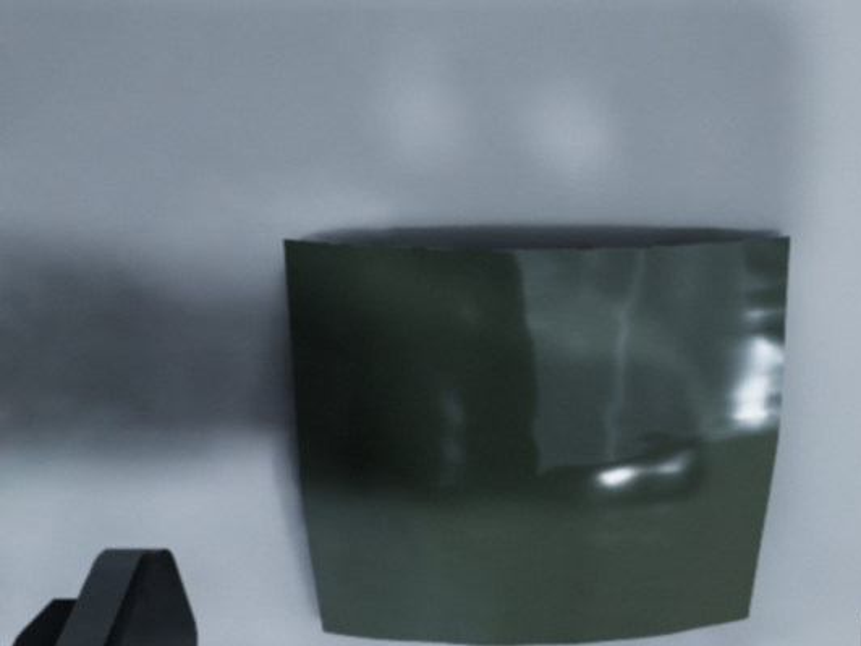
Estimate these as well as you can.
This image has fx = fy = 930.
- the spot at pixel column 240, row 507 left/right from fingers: left by 46 mm
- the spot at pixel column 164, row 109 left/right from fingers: left by 50 mm
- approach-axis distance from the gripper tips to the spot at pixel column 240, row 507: 25 mm
